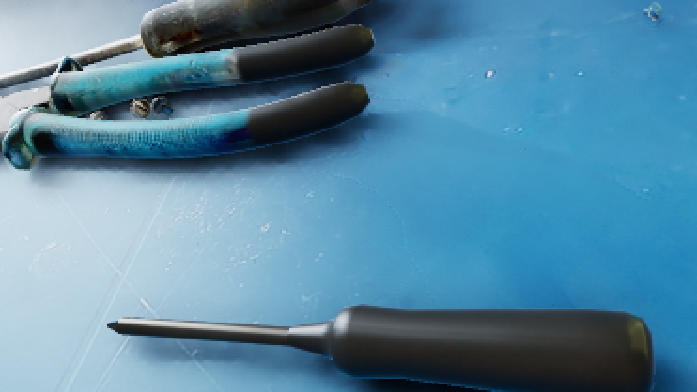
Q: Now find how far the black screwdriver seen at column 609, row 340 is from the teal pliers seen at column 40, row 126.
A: Estimated: 7.8in.
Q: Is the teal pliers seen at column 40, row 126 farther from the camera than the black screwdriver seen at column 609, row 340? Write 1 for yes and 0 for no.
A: 1
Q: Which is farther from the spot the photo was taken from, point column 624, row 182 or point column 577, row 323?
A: The farther one is point column 624, row 182.
